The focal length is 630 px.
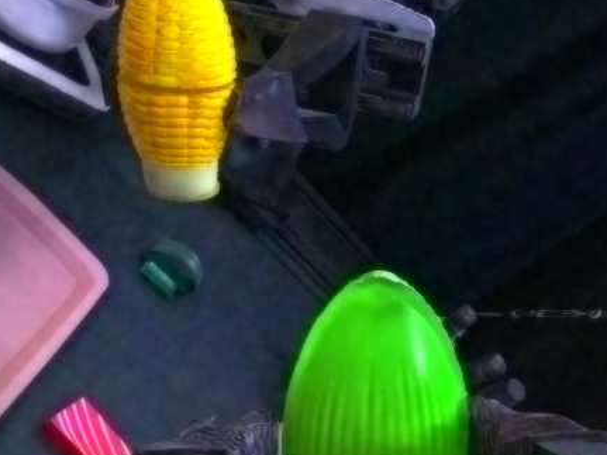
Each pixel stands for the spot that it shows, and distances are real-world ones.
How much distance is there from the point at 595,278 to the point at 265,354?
1.588ft

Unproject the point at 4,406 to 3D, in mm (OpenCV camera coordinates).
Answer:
(-135, 83, 289)

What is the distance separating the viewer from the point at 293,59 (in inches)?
9.58

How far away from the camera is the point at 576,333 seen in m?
0.726

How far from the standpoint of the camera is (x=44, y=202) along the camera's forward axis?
0.432m

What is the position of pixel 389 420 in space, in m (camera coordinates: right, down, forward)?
(0.014, 0.032, 0.098)

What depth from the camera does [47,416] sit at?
0.316m

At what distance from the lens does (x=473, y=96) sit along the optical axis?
0.804 m

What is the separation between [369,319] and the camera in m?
0.102

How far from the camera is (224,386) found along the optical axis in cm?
44.6

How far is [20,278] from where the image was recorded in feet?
1.196

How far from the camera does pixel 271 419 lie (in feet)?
0.338

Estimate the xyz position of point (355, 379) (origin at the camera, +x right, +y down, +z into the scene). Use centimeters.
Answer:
(0.9, 2.5, 9.9)
